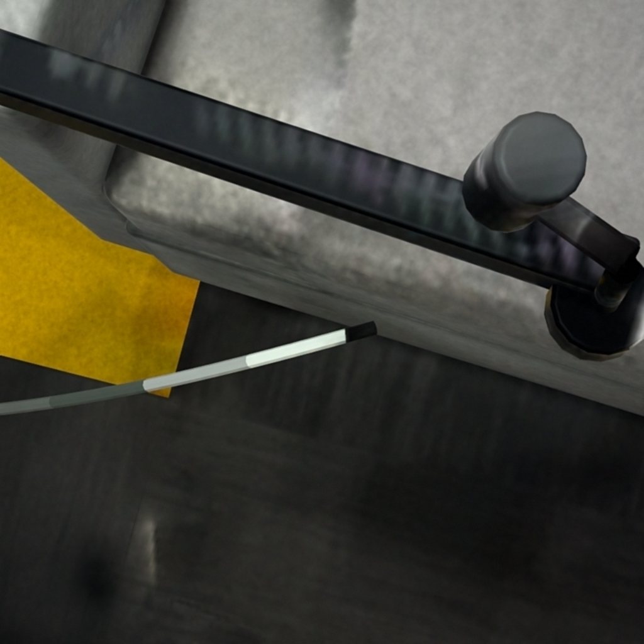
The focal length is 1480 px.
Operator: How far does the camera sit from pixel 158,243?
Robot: Approx. 3.5 ft.
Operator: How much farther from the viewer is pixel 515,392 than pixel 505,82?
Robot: Approx. 1.3 ft.
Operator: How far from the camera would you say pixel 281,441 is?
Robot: Approx. 4.5 ft.
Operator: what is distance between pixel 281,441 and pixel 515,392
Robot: Approx. 0.7 ft.
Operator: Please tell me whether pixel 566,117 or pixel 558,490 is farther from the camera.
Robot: Pixel 558,490.
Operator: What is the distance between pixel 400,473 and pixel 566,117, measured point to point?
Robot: Approx. 1.6 ft.
